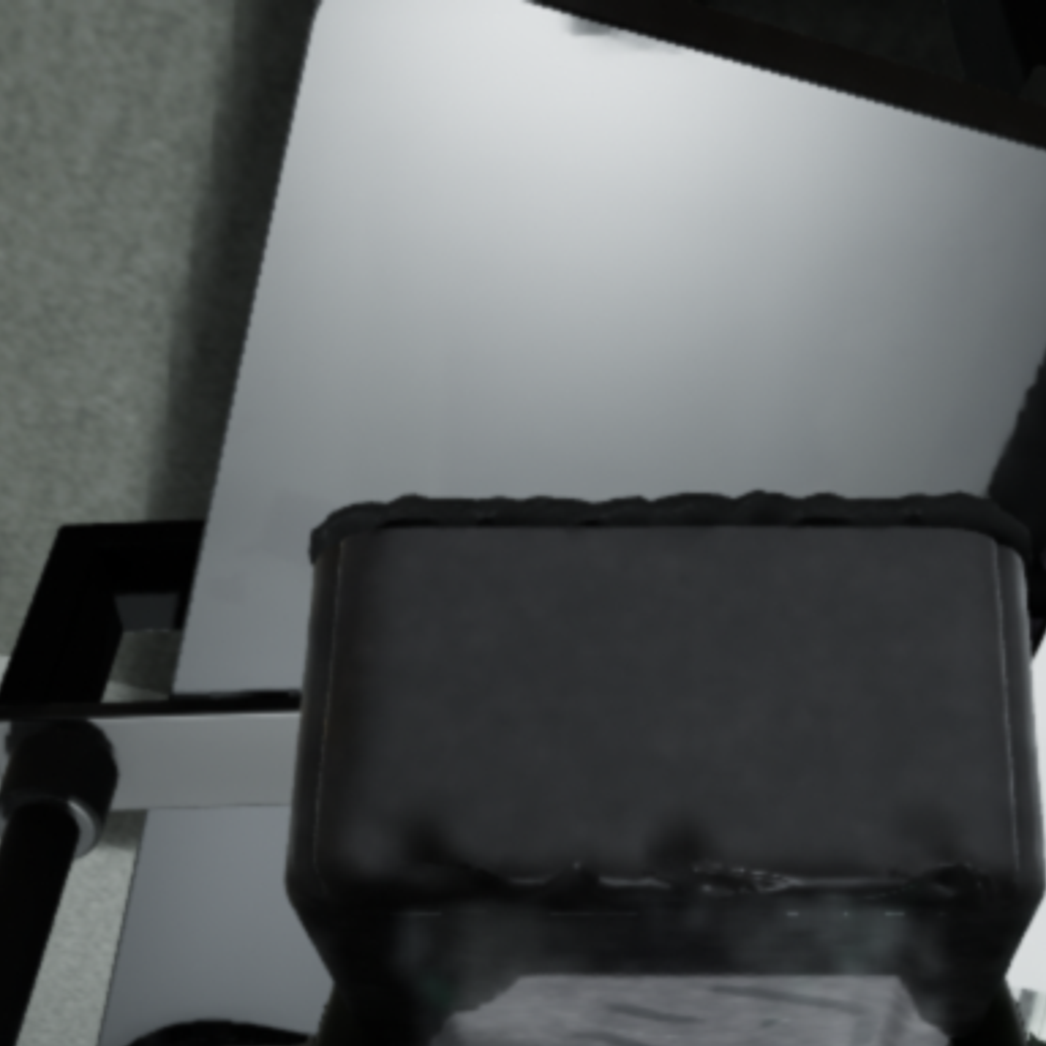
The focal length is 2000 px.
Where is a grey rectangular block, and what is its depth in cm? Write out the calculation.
Location: (666, 780)
Edges: (291, 789), (1040, 789)
Apparent size = 1040 - 291 = 749 px
Real size ≈ 4.9 cm
Depth = focal length × real size / apparent size = 2000 × 4.9 / 749 = 13.1 cm
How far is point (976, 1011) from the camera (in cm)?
15.2
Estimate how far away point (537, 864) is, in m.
0.126
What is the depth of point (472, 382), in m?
0.375
